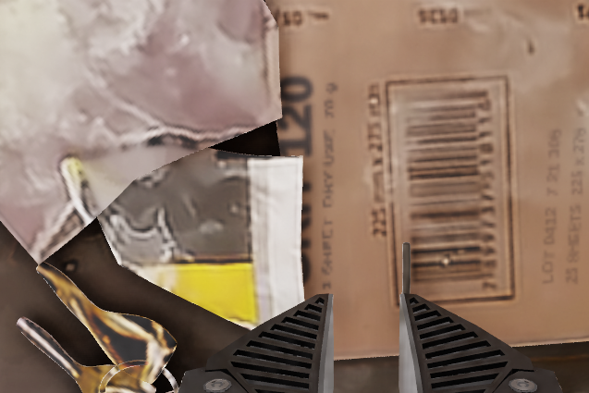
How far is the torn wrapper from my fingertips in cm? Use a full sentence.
Distance from the claw tips to the torn wrapper is estimated at 7.5 cm.

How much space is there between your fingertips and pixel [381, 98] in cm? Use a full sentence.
The separation between the fingertips and pixel [381, 98] measures 8.0 cm.

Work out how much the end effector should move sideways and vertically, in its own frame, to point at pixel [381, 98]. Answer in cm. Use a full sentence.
In the gripper's frame, pointing the fingers straight at pixel [381, 98] calls for a shift of 0.5 cm to the right and 6.0 cm up.

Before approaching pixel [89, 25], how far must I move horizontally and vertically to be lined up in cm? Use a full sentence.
Lining up the fingers on pixel [89, 25] means moving them 8.4 cm to the left and 8.3 cm up.

